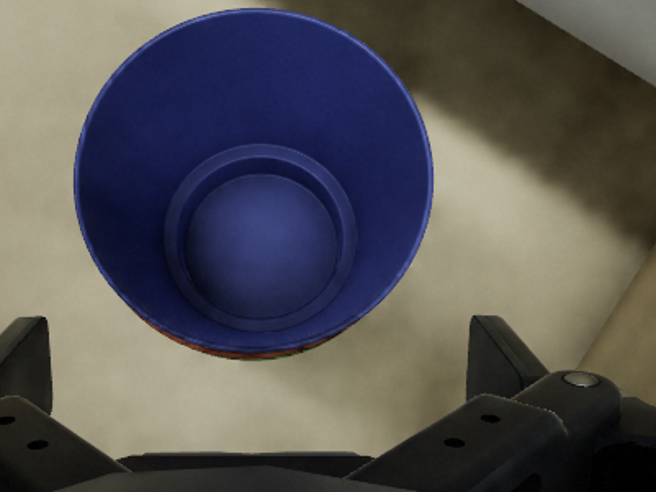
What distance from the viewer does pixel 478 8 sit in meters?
0.315

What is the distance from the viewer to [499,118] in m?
0.306

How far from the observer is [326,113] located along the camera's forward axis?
0.725 feet

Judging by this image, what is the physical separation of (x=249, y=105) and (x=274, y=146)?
2.2cm

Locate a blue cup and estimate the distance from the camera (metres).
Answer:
[218,123], 0.230 metres

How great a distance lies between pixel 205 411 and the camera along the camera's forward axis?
0.278m

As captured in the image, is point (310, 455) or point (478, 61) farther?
point (478, 61)

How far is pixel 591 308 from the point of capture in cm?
29.3

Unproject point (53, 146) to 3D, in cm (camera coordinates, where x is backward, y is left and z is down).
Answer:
(-29.5, 9.8, -3.6)

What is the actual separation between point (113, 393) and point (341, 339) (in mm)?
79

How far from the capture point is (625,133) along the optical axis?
307 millimetres

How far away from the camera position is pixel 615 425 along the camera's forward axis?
0.418 feet

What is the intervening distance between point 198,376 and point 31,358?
12.5 cm

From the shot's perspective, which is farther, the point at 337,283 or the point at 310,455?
the point at 337,283

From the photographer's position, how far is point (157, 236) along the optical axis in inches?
9.17

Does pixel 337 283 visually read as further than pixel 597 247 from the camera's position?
No

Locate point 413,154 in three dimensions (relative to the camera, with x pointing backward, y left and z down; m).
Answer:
(-0.192, -0.019, -0.021)
